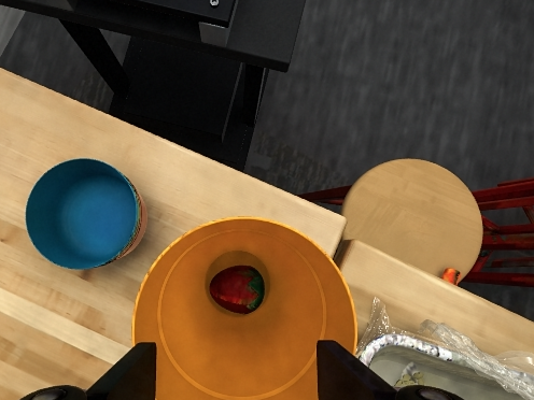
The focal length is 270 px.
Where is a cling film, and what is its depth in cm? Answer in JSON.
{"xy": [517, 380], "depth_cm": 24.9}
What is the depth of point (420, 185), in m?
0.590
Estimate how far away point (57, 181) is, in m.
0.304
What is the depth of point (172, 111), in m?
1.162
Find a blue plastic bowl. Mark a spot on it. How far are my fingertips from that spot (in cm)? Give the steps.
Where the fingertips would meet: pixel (236, 367), depth ≈ 9.4 cm
Blue plastic bowl: pixel (67, 199), depth ≈ 32.8 cm
Ahead = object depth − fingertip depth = 32.8 − 9.4 = 23.4 cm
Right of the fingertips ≈ -20.1 cm
Down from the fingertips ≈ -8.3 cm
Distance = √(ahead² + right² + down²) = √(23.4² + (-20.1)² + (-8.3)²) = 31.9 cm
